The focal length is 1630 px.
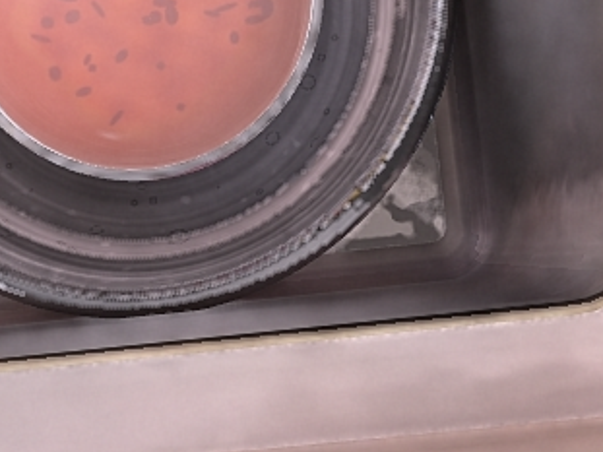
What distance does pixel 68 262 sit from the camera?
528mm

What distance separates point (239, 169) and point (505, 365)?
0.757 ft

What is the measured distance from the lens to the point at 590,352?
1.113ft

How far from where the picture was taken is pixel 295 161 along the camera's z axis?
0.552m

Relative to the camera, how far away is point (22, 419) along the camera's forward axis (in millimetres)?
337

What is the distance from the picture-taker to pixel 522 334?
0.339m

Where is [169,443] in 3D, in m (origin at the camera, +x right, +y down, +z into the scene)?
(-0.027, 0.045, 0.338)

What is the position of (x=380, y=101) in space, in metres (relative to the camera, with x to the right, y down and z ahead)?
(0.026, -0.040, 0.533)

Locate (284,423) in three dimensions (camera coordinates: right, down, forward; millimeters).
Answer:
(-4, 41, 338)

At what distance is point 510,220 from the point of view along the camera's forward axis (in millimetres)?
505

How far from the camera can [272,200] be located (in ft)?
1.793

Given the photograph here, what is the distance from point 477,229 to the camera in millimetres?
554

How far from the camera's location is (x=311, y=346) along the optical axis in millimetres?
338
